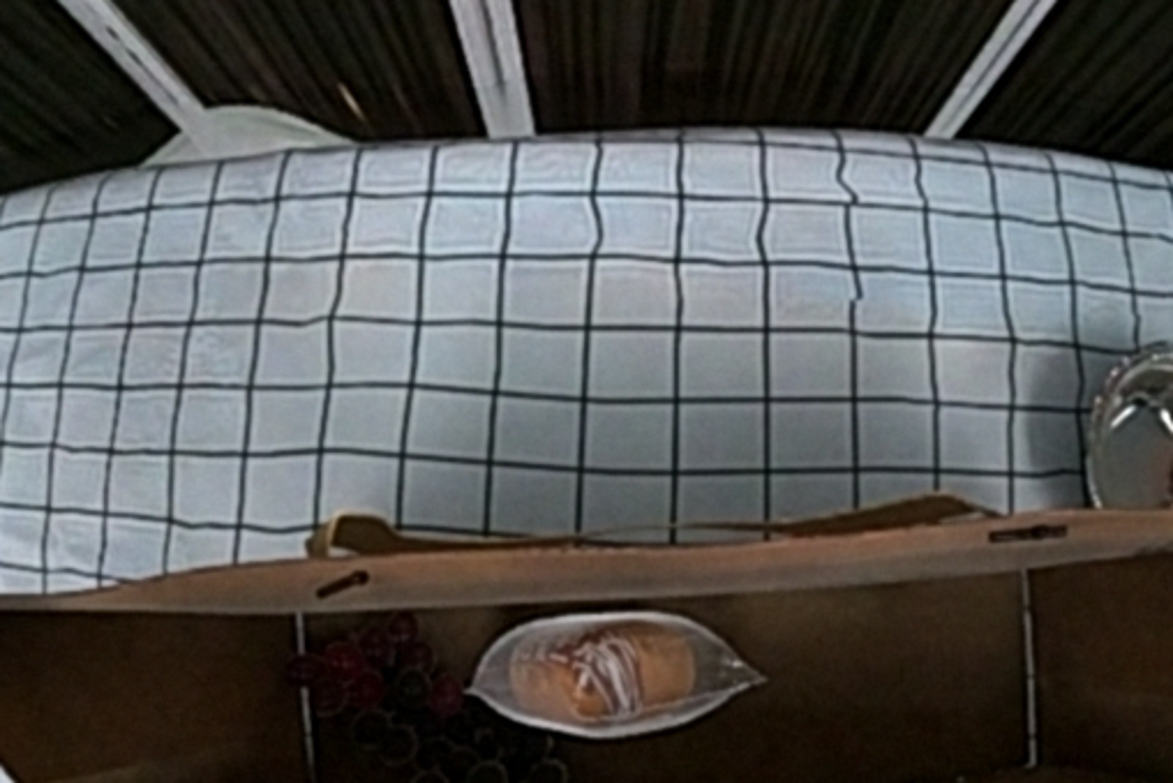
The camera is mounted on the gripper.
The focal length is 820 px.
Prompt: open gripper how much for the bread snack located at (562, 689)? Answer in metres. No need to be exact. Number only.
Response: 0.05

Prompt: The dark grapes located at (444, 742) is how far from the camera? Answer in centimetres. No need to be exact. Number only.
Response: 37

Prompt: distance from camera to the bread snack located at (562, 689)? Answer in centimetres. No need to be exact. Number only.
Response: 31

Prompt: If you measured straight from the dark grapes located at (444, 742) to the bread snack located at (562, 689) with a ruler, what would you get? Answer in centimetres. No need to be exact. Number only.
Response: 10

